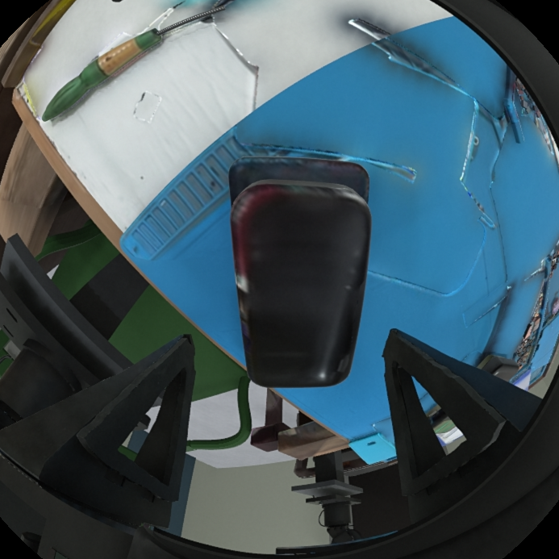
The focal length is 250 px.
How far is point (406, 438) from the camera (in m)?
0.07
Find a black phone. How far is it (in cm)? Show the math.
Pixel: (298, 274)
Edge pixels: (235, 283), (366, 283)
Apparent size = 366 − 235 = 131 px
Physical size ≈ 5.6 cm
Distance from the camera = focal length × physical size / apparent size = 250 × 5.6 / 131 = 10.7 cm
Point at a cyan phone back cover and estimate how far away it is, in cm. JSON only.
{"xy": [365, 448], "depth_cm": 27.5}
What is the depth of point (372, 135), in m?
0.10
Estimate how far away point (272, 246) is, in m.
0.09
